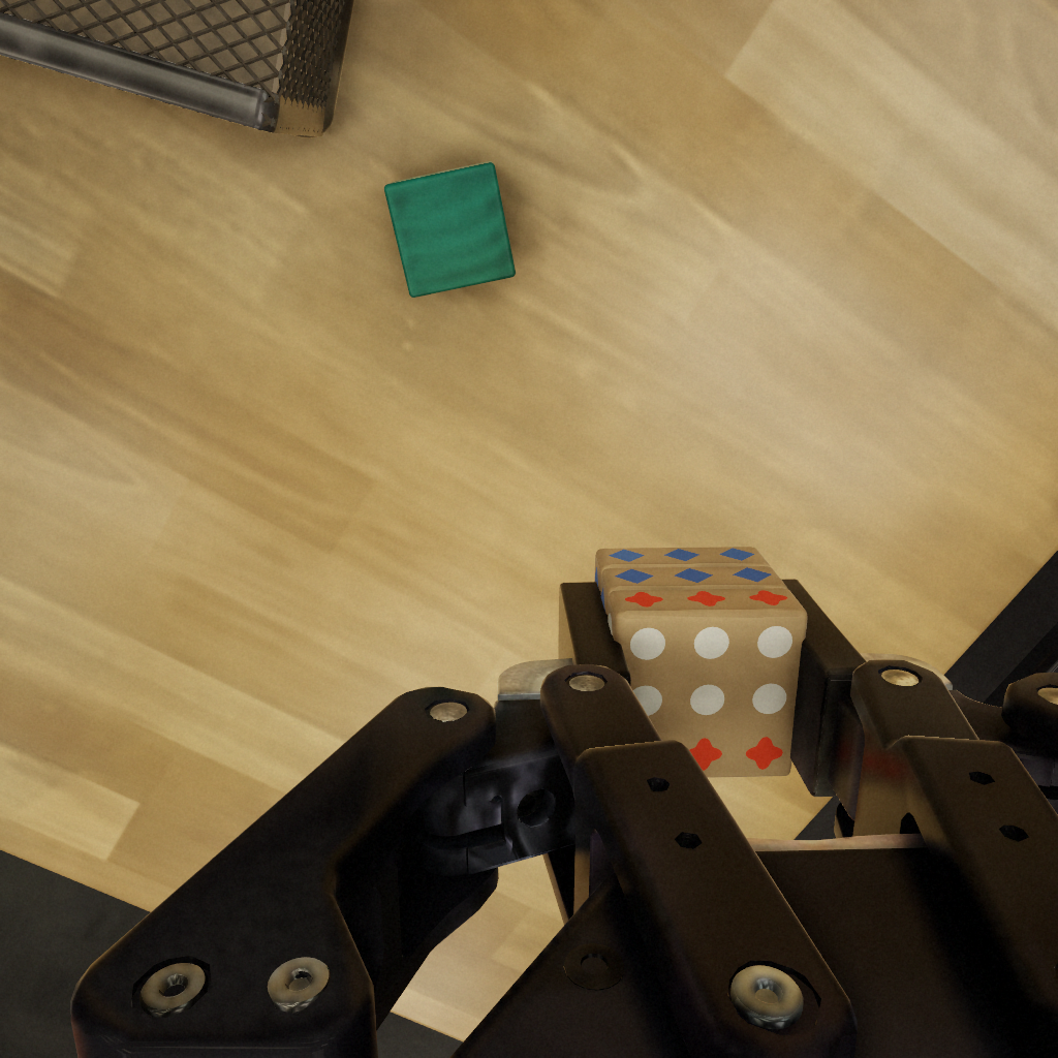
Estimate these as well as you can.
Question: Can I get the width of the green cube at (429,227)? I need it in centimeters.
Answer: 2.5 centimeters

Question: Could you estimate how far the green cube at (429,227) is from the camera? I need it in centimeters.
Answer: 21.1 centimeters

